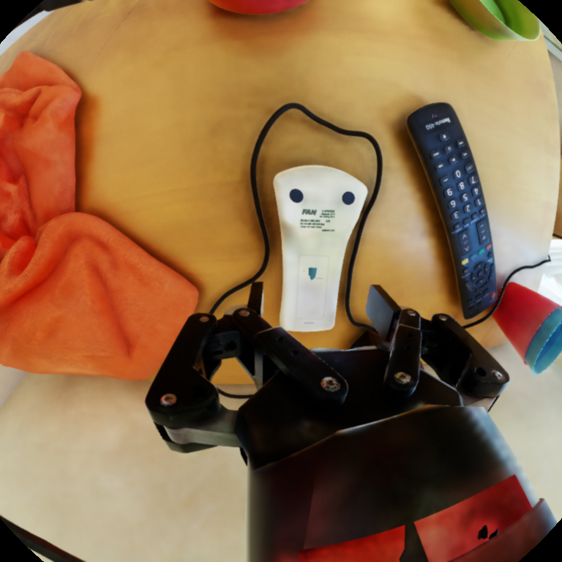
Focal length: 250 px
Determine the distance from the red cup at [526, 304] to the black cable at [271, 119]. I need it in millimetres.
297 mm

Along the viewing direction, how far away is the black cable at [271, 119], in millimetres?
132 mm

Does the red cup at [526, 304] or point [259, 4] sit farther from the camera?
the red cup at [526, 304]

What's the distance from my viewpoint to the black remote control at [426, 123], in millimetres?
143 mm

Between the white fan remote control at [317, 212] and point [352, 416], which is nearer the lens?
point [352, 416]

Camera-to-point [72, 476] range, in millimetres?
150 mm

